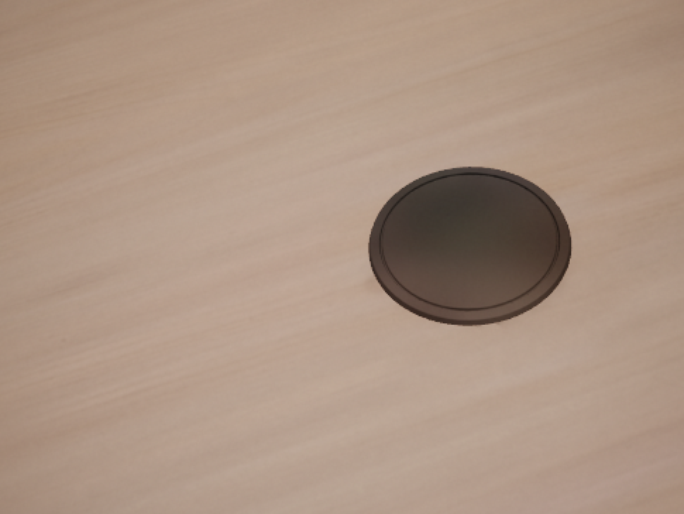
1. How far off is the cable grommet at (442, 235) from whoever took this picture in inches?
~9.3in.
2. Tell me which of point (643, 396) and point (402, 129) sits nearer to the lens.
Point (643, 396).
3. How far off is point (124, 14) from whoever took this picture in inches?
~12.4in.
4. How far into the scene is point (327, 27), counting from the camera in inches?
~11.7in.
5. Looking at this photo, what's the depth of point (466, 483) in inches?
~7.8in.
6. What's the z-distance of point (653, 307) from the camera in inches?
~8.6in.
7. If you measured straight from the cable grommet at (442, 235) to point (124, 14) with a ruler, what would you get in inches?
~5.7in.
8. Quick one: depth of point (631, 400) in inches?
~8.0in.
